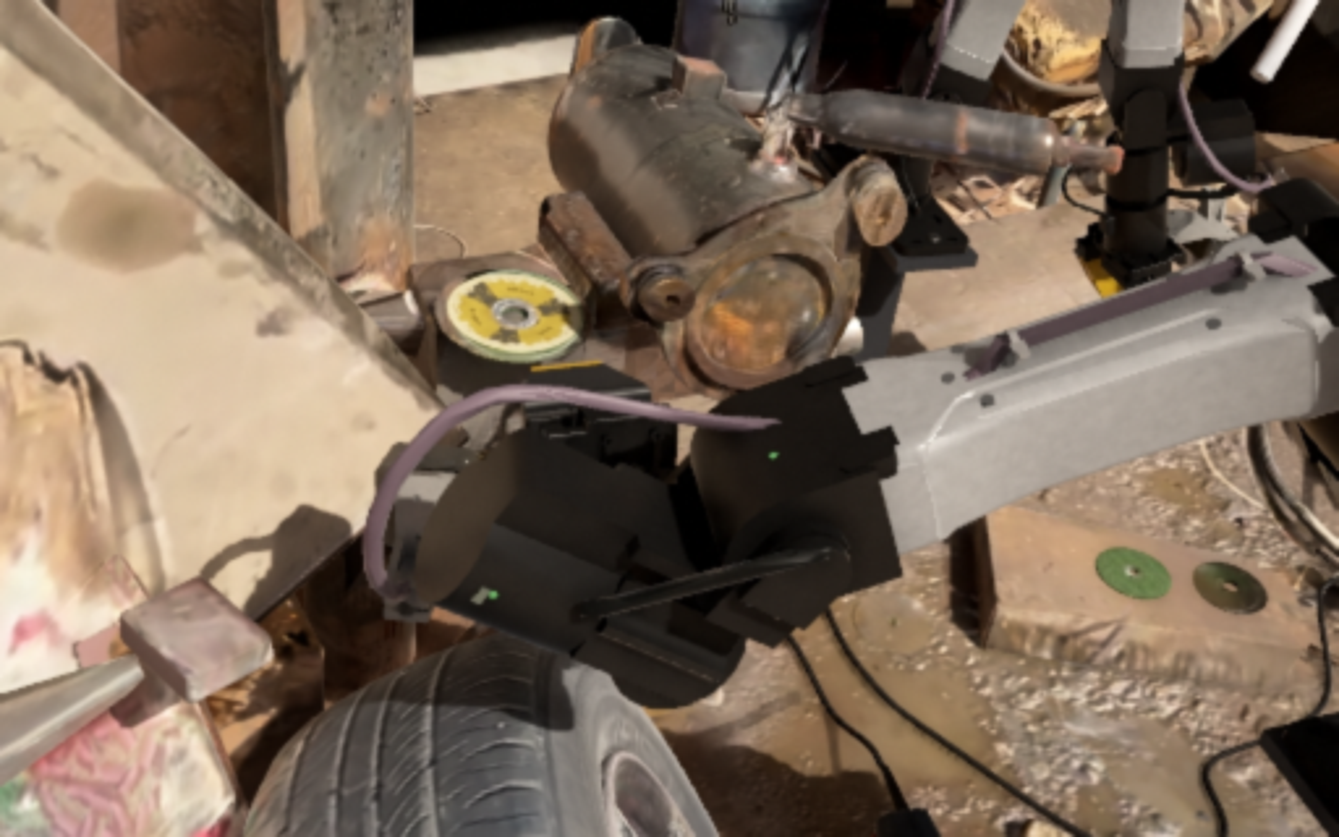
(1) Next, the distance between the light brown block at <1013, 547> and the dark metal cylinder at <636, 145>.
Solution: The distance is about 0.78 m.
(2) Which one's nearer, the light brown block or the yellow grinding disc at <545, 299>?
Solution: The yellow grinding disc is the nearer one.
(3) How big is the light brown block along its longest side?
Solution: About 0.30 m.
(4) How far does the green grinding disc at <1115, 579> lie from the point of view of this shot?
Solution: Estimated at 1.44 m.
(5) Depth reading at the dark metal cylinder?
Solution: The camera is 0.84 m from the dark metal cylinder.
(6) Along the viewing direction, how far away is the grey-green disc at <1209, 574>?
Solution: The camera is 1.46 m from the grey-green disc at <1209, 574>.
